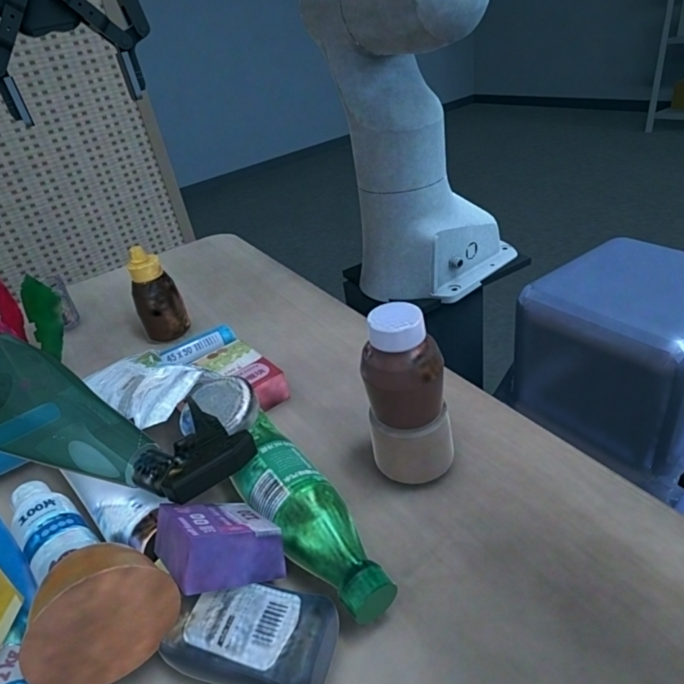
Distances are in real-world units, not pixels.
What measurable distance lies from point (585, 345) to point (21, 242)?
1.190 meters

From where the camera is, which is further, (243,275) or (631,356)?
(243,275)

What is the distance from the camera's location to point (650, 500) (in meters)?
0.382

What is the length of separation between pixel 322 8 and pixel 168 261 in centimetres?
52.4

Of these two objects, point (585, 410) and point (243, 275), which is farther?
point (243, 275)

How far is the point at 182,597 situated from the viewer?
32.5cm

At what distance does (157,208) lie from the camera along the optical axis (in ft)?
4.421

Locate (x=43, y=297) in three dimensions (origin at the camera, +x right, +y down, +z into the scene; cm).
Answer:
(-33.2, -5.0, 56.9)

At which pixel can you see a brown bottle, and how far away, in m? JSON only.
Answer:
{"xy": [423, 419], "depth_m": 0.389}

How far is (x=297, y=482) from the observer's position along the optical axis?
1.208 feet

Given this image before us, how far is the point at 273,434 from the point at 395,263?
0.316 m

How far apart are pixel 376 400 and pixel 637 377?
11.72 inches

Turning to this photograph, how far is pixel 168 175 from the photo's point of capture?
133.4cm

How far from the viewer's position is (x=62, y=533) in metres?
0.374

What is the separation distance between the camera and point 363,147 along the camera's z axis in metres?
0.597

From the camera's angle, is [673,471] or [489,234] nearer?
[673,471]

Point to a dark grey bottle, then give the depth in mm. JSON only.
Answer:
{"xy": [278, 634], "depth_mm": 297}

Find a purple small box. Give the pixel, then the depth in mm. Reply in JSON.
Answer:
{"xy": [189, 536], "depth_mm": 315}

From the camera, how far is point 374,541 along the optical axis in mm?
388

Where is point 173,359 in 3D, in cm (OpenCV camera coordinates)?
(-18.7, 2.0, 57.1)
